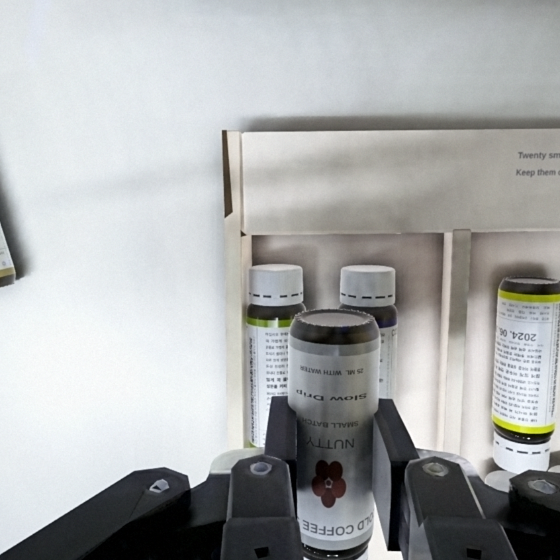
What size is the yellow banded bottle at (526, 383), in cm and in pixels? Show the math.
Actual span ≈ 6.5 cm
Edge pixels: (523, 442), (532, 276)
Apparent span = √((532 − 523)² + (442 − 276)²) = 166 px
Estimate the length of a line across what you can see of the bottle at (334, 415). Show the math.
Actual span ≈ 6.5 cm
Edge pixels: (334, 309), (334, 559)
Apparent span = 559 − 309 = 250 px
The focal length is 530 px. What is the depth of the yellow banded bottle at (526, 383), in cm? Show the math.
Distance = focal length × actual span ÷ apparent span = 530 × 6.5 ÷ 166 = 20.8 cm
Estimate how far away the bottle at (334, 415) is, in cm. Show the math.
Distance = focal length × actual span ÷ apparent span = 530 × 6.5 ÷ 250 = 13.8 cm
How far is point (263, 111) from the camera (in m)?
0.213
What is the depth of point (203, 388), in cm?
23.1
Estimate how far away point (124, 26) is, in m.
0.208
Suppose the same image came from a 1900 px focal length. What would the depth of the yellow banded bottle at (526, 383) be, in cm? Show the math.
Distance = focal length × actual span ÷ apparent span = 1900 × 6.5 ÷ 166 = 74.4 cm
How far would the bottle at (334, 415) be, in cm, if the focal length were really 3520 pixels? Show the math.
Distance = focal length × actual span ÷ apparent span = 3520 × 6.5 ÷ 250 = 91.5 cm
